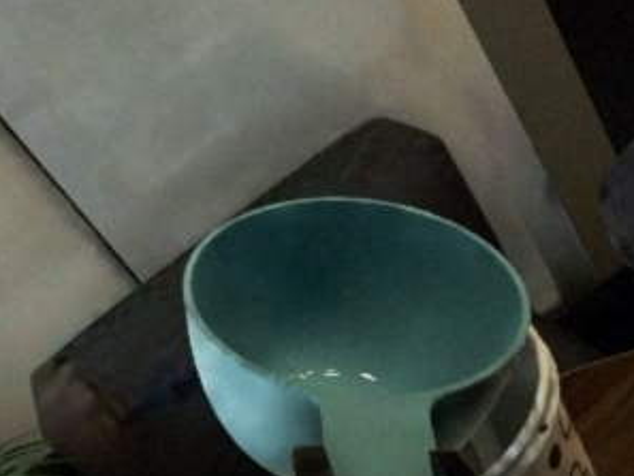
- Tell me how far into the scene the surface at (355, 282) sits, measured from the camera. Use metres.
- about 0.26 meters
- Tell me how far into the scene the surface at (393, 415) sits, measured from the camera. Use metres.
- about 0.17 meters
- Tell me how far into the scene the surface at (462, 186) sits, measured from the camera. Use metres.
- about 1.53 meters
